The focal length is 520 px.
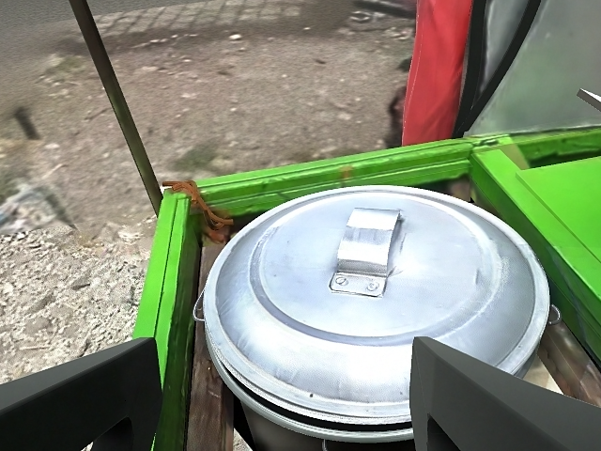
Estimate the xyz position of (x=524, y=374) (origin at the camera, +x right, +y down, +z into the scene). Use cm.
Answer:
(14.9, 9.9, 33.7)

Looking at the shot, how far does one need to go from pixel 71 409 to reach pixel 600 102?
1.363 ft

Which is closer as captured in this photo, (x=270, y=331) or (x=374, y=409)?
(x=374, y=409)

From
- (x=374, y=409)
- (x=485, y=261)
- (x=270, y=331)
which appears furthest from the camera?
(x=485, y=261)

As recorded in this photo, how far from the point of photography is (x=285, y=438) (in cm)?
37.1

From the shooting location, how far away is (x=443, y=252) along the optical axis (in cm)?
39.7

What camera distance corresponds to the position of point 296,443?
366mm

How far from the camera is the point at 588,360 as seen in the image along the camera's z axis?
408 mm

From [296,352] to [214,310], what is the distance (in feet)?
0.287

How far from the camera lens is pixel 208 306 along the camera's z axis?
40.4cm

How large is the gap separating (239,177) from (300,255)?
208 mm

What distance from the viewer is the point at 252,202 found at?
56.7cm

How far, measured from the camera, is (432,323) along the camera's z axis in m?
0.340

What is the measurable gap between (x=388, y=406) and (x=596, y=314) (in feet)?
0.624

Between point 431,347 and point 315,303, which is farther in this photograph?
point 315,303

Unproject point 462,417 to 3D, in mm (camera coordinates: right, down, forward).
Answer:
(20, 23, 62)

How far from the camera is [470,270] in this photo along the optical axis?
0.377m
